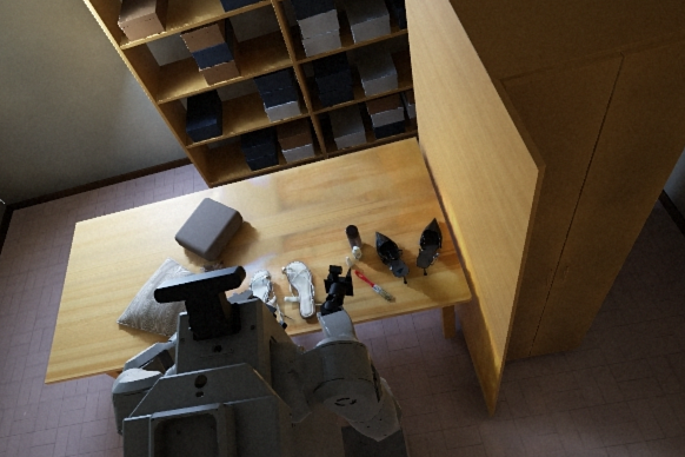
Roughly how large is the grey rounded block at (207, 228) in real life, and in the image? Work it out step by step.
Physical span: about 25.3 cm
Opposite edges: (191, 251), (225, 205)
Span in pixels = sqrt((225 - 191)^2 + (251 - 205)^2) = 57 px
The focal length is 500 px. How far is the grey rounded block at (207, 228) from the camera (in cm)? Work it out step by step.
Distance = focal length * physical span / span in pixels = 500 * 25.3 / 57 = 221.9 cm
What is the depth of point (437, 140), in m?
1.818
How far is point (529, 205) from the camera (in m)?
0.940
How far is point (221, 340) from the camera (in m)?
0.984
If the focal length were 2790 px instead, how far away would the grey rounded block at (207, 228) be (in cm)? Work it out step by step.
Distance = focal length * physical span / span in pixels = 2790 * 25.3 / 57 = 1238.4 cm
